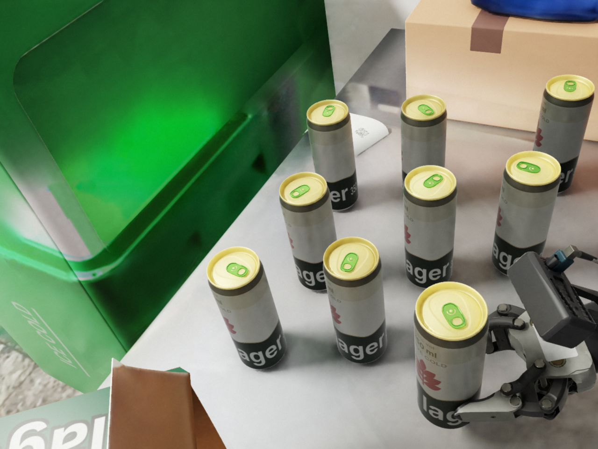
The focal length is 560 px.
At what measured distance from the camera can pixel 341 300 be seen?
0.539 metres

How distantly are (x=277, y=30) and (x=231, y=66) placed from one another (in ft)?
0.605

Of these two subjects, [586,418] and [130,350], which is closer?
[586,418]

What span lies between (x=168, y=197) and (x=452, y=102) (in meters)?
0.538

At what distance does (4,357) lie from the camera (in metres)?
1.779

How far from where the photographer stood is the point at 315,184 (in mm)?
619

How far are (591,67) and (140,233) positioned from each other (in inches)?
29.89

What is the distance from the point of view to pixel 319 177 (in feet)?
2.045

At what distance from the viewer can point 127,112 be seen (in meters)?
0.932

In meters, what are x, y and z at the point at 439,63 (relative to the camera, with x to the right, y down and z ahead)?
(0.214, -0.246, 0.848)

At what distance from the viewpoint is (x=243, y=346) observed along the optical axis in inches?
23.62

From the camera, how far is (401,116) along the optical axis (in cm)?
69.1

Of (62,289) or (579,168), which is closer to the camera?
(579,168)

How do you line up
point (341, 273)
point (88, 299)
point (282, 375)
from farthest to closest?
1. point (88, 299)
2. point (282, 375)
3. point (341, 273)

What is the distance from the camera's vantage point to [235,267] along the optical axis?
0.549m

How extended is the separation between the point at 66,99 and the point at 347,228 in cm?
45.5

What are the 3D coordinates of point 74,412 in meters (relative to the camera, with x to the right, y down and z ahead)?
(-0.175, 0.146, 0.432)
